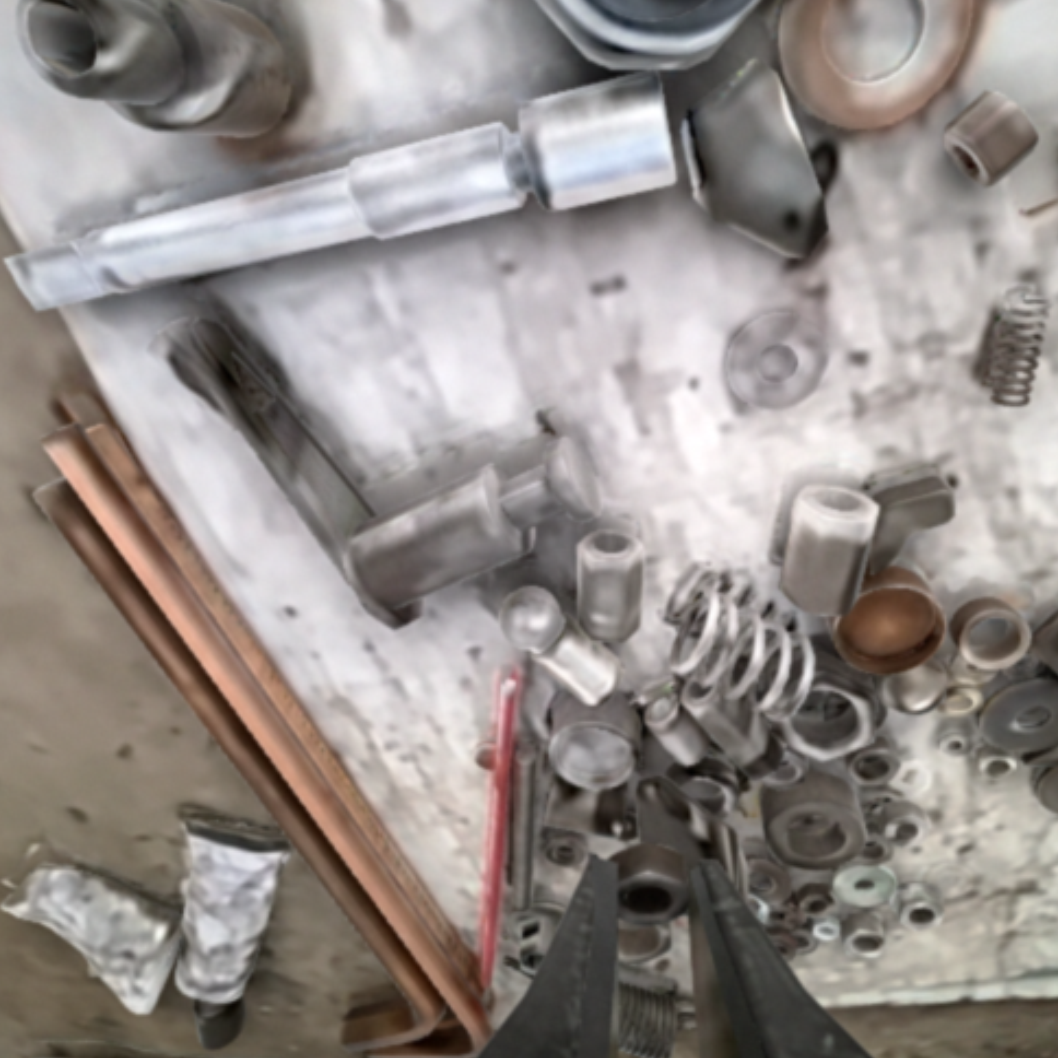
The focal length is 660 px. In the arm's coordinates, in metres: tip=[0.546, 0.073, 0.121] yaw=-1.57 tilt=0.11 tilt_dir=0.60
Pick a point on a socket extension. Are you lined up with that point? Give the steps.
Socket extension: at (613, 116)
Going straight down, the gripper lands at: (653, 612)
Offset right in the image ≈ -0.008 m
Offset up in the image ≈ 0.107 m
Image right, in the arm's axes = (cos(yaw), sin(yaw)) = (cos(-1.57), sin(-1.57)) = (0.001, -1.000)
Image up, in the arm's axes = (-sin(yaw), cos(yaw)) = (1.000, 0.001)
Move = offset right × image right + offset up × image up = -0.008 × (0.001, -1.000) + 0.107 × (1.000, 0.001) = (0.107, 0.008) m
Goal = tip + move = (0.546, 0.073) + (0.107, 0.008) = (0.653, 0.081) m
Length of the move = √(0.107² + 0.008²) = 0.107 m
Lined up (within 0.02 m)? 0.107 ≥ 0.02, so no
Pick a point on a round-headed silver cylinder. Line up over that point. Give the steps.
Round-headed silver cylinder: at (554, 641)
Going straight down, the gripper lands at: (653, 612)
Offset right in the image ≈ -0.022 m
Offset up in the image ≈ 0.000 m
Image right, in the arm's axes = (cos(yaw), sin(yaw)) = (cos(-1.57), sin(-1.57)) = (0.001, -1.000)
Image up, in the arm's axes = (-sin(yaw), cos(yaw)) = (1.000, 0.001)
Move = offset right × image right + offset up × image up = -0.022 × (0.001, -1.000) + 0.000 × (1.000, 0.001) = (0.000, 0.022) m
Goal = tip + move = (0.546, 0.073) + (0.000, 0.022) = (0.546, 0.095) m
Length of the move = √(0.000² + 0.022²) = 0.022 m
Already lined up (within 0.02 m)? 0.022 ≥ 0.02, so no
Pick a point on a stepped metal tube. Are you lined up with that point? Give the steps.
Stepped metal tube: at (221, 64)
Going straight down, the gripper lands at: (653, 612)
Offset right in the image ≈ -0.067 m
Offset up in the image ≈ 0.114 m
Image right, in the arm's axes = (cos(yaw), sin(yaw)) = (cos(-1.57), sin(-1.57)) = (0.001, -1.000)
Image up, in the arm's axes = (-sin(yaw), cos(yaw)) = (1.000, 0.001)
Move = offset right × image right + offset up × image up = -0.067 × (0.001, -1.000) + 0.114 × (1.000, 0.001) = (0.114, 0.067) m
Goal = tip + move = (0.546, 0.073) + (0.114, 0.067) = (0.660, 0.140) m
Length of the move = √(0.114² + 0.067²) = 0.132 m
Lined up (within 0.02 m)? 0.132 ≥ 0.02, so no
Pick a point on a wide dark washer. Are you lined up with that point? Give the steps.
Wide dark washer: at (1002, 711)
Going straight down, the gripper lands at: (653, 612)
Offset right in the image ≈ 0.086 m
Offset up in the image ≈ -0.022 m
Image right, in the arm's axes = (cos(yaw), sin(yaw)) = (cos(-1.57), sin(-1.57)) = (0.001, -1.000)
Image up, in the arm's axes = (-sin(yaw), cos(yaw)) = (1.000, 0.001)
Move = offset right × image right + offset up × image up = 0.086 × (0.001, -1.000) + (-0.022) × (1.000, 0.001) = (-0.022, -0.086) m
Goal = tip + move = (0.546, 0.073) + (-0.022, -0.086) = (0.524, -0.013) m
Length of the move = √((-0.022)² + (-0.086)²) = 0.089 m
Lined up (within 0.02 m)? 0.089 ≥ 0.02, so no
